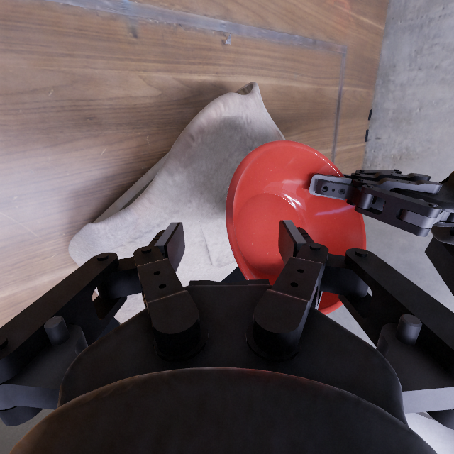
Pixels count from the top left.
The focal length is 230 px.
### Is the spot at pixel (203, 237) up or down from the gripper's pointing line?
To aim directly at the spot at pixel (203, 237), the end effector must shift, in its own frame, down.

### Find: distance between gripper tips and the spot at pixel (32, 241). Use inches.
Around 13.0 inches to the spot at pixel (32, 241).

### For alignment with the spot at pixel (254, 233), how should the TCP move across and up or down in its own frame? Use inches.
The gripper should go 0.9 inches to the right and 1.4 inches down.

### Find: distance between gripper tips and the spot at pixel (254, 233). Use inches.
Around 3.7 inches to the spot at pixel (254, 233).

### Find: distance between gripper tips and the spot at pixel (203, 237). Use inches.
Around 8.1 inches to the spot at pixel (203, 237).

